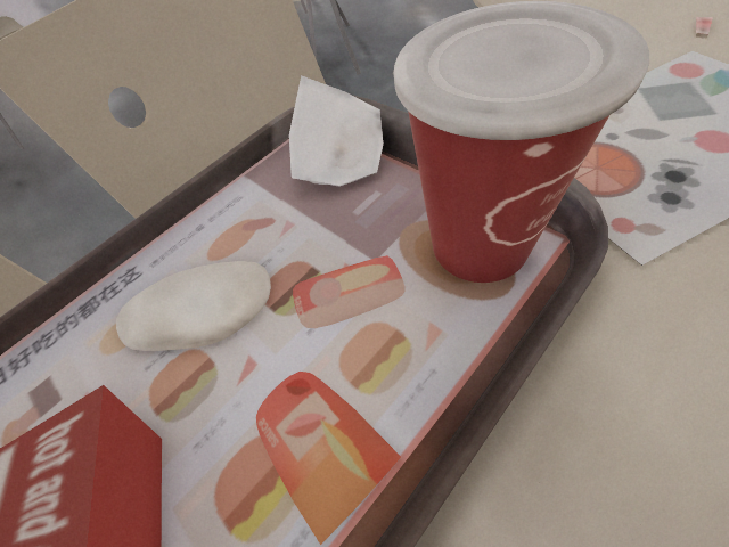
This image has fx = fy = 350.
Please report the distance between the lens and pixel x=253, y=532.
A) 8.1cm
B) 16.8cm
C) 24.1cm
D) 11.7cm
B
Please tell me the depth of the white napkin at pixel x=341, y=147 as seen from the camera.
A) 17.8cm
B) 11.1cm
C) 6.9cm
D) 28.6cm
D
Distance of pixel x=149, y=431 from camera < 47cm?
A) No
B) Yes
B
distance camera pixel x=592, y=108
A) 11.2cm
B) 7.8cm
A
